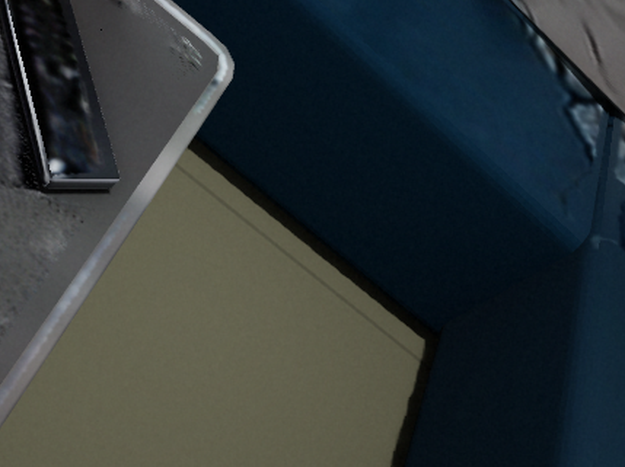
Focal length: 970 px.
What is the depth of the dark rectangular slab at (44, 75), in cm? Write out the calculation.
Actual size ≈ 4.7 cm
Endpoints: (17, 83), (88, 65)
Size in the image = √((88 - 17)² + (83 - 65)²) = 73 px
Depth = focal length · actual size / size in the image = 970 · 4.7 / 73 = 62.5 cm
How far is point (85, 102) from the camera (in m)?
0.594
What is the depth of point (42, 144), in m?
0.561
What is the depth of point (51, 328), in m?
0.523
